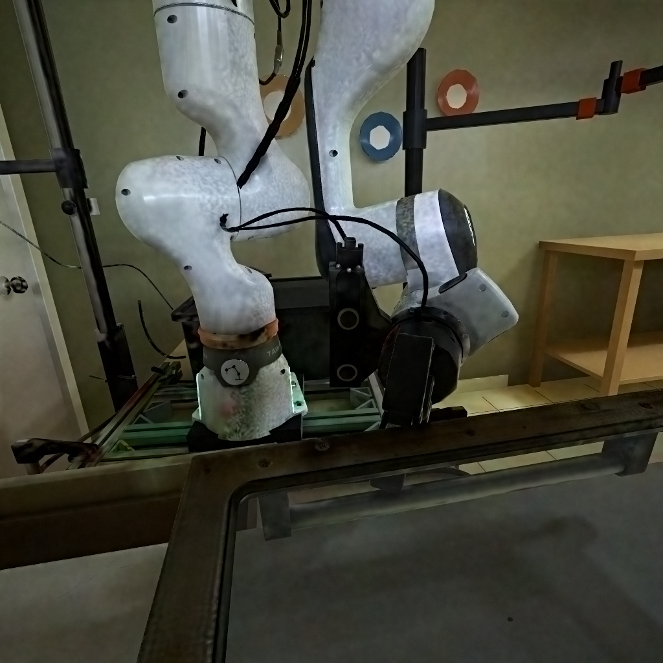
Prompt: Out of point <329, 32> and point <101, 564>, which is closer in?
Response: Point <101, 564>

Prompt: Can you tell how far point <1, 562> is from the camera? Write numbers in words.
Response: Four hundred eleven millimetres

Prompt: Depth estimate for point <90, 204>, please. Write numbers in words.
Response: Seven hundred sixty-six millimetres

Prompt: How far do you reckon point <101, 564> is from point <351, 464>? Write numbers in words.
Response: One hundred ninety-one millimetres

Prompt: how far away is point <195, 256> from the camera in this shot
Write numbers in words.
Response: Four hundred sixty-eight millimetres

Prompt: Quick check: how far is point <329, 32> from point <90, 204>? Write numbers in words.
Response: Six hundred thirty-two millimetres

